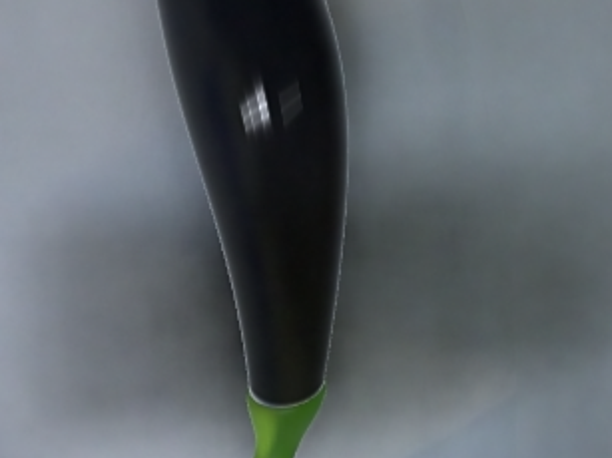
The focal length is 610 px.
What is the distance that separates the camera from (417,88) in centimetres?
19.6

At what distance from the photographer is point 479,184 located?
207mm

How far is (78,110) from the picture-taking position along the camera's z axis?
16.9 centimetres

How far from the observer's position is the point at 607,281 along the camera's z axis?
0.230m

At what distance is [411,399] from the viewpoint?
214mm

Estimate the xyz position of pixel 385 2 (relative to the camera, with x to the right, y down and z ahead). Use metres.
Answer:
(0.028, -0.072, 0.189)

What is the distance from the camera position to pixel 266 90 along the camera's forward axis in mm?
141

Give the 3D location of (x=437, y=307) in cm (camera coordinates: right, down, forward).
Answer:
(4.6, 2.6, 21.0)

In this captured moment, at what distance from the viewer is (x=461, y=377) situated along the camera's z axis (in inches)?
8.60

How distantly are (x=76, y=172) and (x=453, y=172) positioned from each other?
120mm

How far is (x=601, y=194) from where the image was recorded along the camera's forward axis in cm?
22.2

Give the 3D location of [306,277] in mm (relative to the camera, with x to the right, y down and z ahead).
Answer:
(0, 13, 161)

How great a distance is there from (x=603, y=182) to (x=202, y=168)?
156 millimetres

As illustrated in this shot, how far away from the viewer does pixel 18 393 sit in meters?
0.176

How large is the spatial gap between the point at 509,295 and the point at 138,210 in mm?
134
